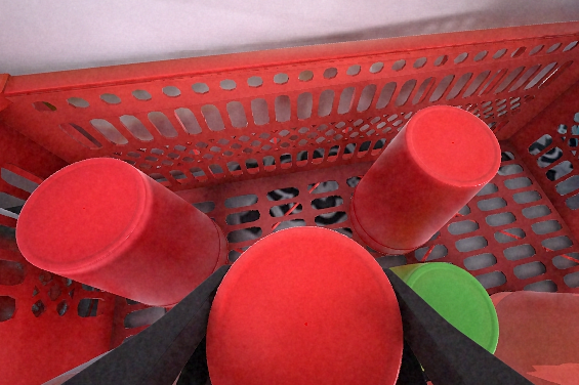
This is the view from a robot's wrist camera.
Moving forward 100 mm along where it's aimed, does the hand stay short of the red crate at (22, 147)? no
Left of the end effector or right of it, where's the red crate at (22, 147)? Left, no doubt.
